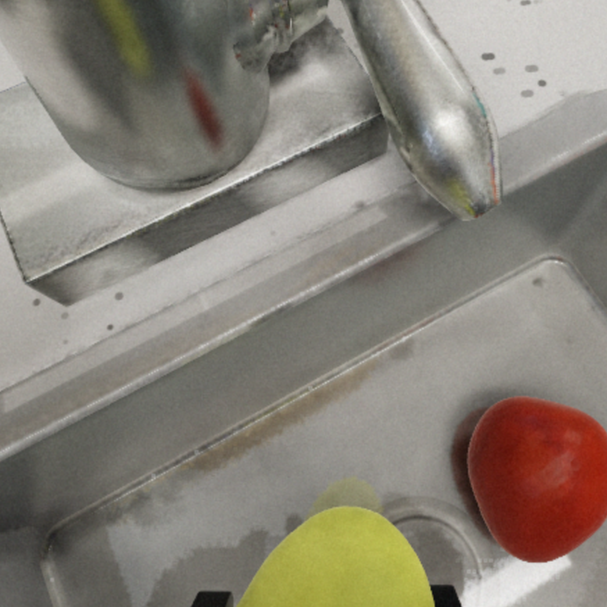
**From the viewpoint of this shot, is the red tomato seen at column 536, row 474 under 0.077 m away? Write 1 for yes and 0 for no.**
0

**depth of the point at column 172, row 196
(in m)**
0.119 m from the camera.

**How far is the point at column 225, row 338 from where the picture was taken? (in m)**
Approximately 0.125 m.

**The red tomato seen at column 536, row 474 and the point at column 227, row 393: distance? (in m)**
Approximately 0.088 m.

**How far does the point at column 227, row 393 lie from the point of view of this shot? (in m)**
About 0.155 m.

